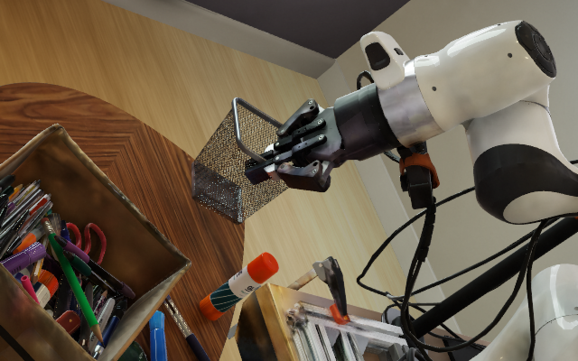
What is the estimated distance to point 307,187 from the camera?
5.560ft

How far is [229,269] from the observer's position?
6.072 feet

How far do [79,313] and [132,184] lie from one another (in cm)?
32.9

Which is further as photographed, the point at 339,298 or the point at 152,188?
the point at 339,298

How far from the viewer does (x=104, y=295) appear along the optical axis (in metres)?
1.541

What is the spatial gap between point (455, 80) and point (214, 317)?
0.389m

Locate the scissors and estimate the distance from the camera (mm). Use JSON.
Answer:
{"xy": [91, 225], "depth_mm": 1593}

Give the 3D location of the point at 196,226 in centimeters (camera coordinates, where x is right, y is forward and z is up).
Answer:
(-11.1, 185.3, -5.5)

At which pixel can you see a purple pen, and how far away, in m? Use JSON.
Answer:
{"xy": [115, 282], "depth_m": 1.580}

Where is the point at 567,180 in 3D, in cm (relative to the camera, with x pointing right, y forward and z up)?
(29.5, 164.0, 0.0)

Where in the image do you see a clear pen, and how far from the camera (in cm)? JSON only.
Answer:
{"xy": [13, 243], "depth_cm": 146.4}

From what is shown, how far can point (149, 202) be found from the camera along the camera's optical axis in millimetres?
1808

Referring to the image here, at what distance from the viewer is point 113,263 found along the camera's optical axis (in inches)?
63.53

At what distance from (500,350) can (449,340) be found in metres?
0.547

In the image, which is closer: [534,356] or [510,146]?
[510,146]

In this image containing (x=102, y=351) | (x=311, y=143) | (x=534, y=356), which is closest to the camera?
(x=102, y=351)

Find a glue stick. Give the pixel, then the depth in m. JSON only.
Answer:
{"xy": [232, 291], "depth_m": 1.731}

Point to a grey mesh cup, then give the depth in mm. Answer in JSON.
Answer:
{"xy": [222, 194], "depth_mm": 1834}

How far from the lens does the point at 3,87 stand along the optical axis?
1728mm

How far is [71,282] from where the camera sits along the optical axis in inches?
58.81

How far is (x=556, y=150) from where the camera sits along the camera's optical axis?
1658 millimetres

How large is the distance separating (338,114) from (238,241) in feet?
0.955
